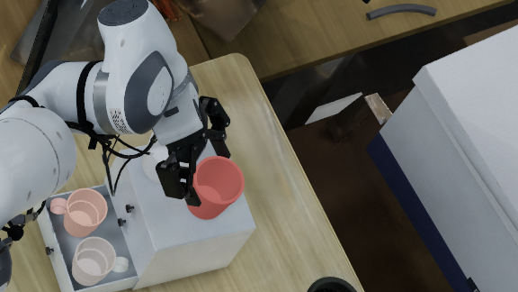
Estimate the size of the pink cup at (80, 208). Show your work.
Actual span ≈ 7.3 cm
Edge pixels: (63, 222), (100, 193)
Apparent span = √((100 - 63)² + (222 - 193)²) = 47 px
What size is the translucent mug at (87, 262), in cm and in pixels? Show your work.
Actual span ≈ 6.9 cm
Edge pixels: (72, 269), (114, 250)
Apparent span = √((114 - 72)² + (269 - 250)²) = 46 px
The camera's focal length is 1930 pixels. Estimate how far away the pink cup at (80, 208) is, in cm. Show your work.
Distance = focal length × actual span / apparent span = 1930 × 7.3 / 47 = 299.8 cm
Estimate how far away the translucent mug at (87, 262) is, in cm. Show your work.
Distance = focal length × actual span / apparent span = 1930 × 6.9 / 46 = 289.5 cm
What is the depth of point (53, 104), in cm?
252.6
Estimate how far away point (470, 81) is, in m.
3.134
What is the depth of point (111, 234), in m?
2.953
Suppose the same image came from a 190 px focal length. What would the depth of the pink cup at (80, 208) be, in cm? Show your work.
Distance = focal length × actual span / apparent span = 190 × 7.3 / 47 = 29.5 cm
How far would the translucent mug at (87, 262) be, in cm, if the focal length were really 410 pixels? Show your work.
Distance = focal length × actual span / apparent span = 410 × 6.9 / 46 = 61.5 cm
